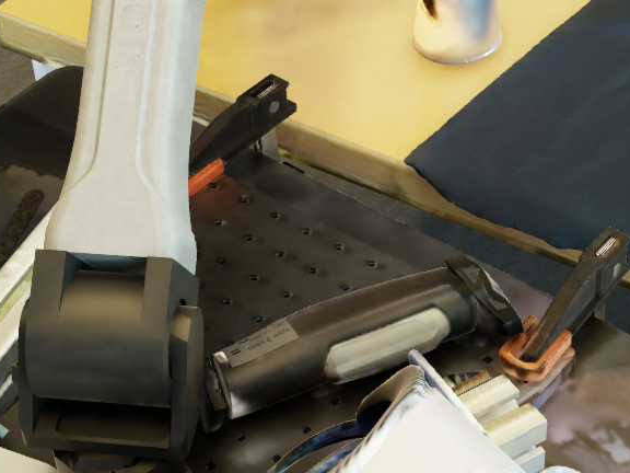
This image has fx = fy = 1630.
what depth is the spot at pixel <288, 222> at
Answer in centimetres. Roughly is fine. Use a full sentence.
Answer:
The estimated depth of the spot at pixel <288, 222> from the camera is 102 cm.
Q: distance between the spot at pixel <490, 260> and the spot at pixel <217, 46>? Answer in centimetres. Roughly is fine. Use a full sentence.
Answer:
The distance from the spot at pixel <490, 260> to the spot at pixel <217, 46> is 95 cm.
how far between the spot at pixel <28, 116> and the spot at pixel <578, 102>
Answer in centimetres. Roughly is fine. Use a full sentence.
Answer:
Taking depth into account, the spot at pixel <28, 116> and the spot at pixel <578, 102> are 38 cm apart.
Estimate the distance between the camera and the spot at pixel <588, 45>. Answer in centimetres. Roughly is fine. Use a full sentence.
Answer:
The distance from the camera to the spot at pixel <588, 45> comes out to 115 cm.
